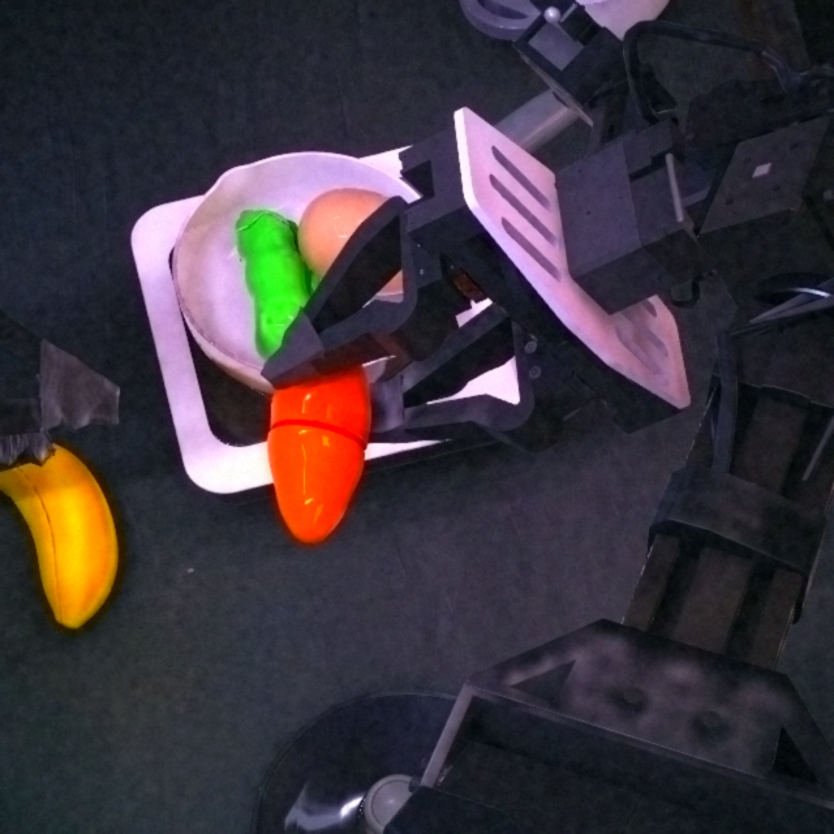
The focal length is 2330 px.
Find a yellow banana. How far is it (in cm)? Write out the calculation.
Location: (76, 563)
Edge pixels: (36, 548), (111, 516)
Apparent size = √((111 - 36)² + (548 - 516)²) = 82 px
True size ≈ 3.4 cm
Depth = focal length · true size / apparent size = 2330 · 3.4 / 82 = 96.6 cm
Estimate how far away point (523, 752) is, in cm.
58.5
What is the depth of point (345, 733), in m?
0.933
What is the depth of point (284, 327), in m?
0.967
